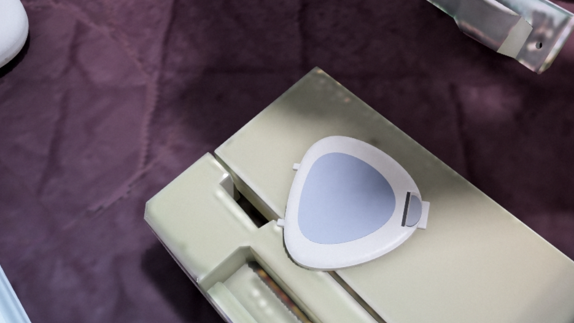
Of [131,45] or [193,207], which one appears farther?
[131,45]

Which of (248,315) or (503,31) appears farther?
(503,31)

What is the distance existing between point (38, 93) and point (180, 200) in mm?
103

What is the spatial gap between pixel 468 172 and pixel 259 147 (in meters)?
0.071

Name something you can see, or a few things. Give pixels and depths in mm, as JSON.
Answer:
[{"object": "small rectangular plate", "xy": [510, 26], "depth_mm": 210}, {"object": "white rounded casing", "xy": [334, 226], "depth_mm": 146}]

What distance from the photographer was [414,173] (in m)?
0.154

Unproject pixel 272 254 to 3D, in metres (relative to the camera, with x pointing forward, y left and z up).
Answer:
(0.148, 0.003, -0.022)

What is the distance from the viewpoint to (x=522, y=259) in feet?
0.455

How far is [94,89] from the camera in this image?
0.761 feet

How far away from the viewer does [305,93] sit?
17.2 centimetres

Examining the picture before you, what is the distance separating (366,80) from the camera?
0.726ft

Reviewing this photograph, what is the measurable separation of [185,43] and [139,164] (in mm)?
58

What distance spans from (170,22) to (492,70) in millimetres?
125

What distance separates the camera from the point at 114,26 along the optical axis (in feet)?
0.824

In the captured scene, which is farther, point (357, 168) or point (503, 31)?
point (503, 31)

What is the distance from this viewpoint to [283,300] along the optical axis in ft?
0.497

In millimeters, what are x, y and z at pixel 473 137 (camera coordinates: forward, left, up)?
(201, -60, 8)

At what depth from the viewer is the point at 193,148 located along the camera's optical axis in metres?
0.212
